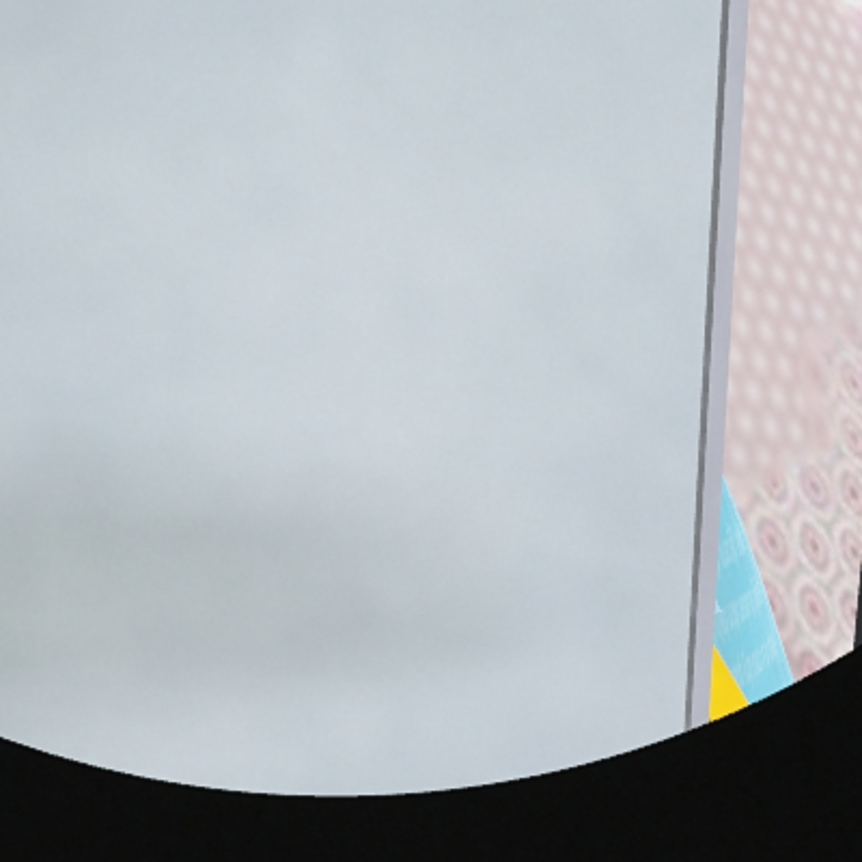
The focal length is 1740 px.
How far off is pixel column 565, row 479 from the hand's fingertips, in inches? 1.3 inches.
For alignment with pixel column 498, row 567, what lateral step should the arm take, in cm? Right 2.5 centimetres.
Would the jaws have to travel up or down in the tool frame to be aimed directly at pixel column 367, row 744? Down.
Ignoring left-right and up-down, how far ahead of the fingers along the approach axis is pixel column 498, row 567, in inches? 0.4 inches.
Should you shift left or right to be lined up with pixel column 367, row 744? Right.
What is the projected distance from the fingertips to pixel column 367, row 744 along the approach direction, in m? 0.010 metres.
